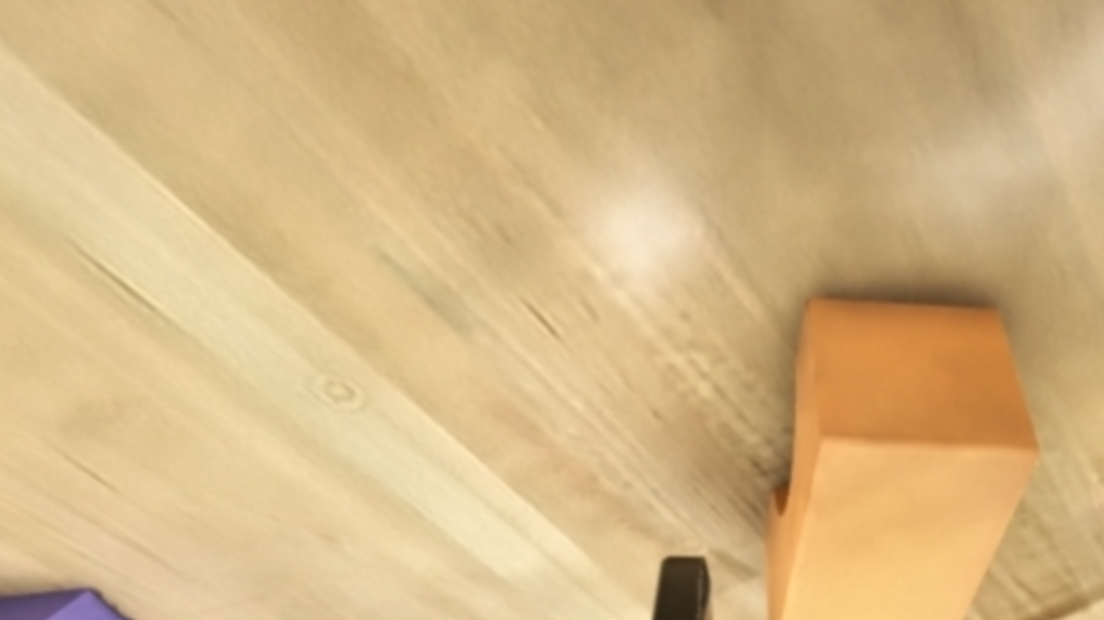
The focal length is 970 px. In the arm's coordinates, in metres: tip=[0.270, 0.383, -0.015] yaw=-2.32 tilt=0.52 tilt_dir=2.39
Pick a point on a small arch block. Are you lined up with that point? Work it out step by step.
Small arch block: pixel (885, 538)
Going straight down, the gripper lands at: (903, 520)
Error right in the picture ≈ -0.003 m
Error up in the picture ≈ -0.006 m
Picture right, in the arm's axes = (cos(yaw), sin(yaw)) = (cos(-2.32), sin(-2.32)) = (-0.681, -0.732)
Picture up, in the arm's axes = (-sin(yaw), cos(yaw)) = (0.732, -0.681)
Move = error right × picture right + error up × picture up = -0.003 × (-0.681, -0.732) + (-0.006) × (0.732, -0.681) = (-0.002, 0.006) m
Goal = tip + move = (0.270, 0.383) + (-0.002, 0.006) = (0.268, 0.389) m
Length of the move = √((-0.002)² + 0.006²) = 0.006 m
Lined up (within 0.02 m)? 0.006 < 0.02, so yes
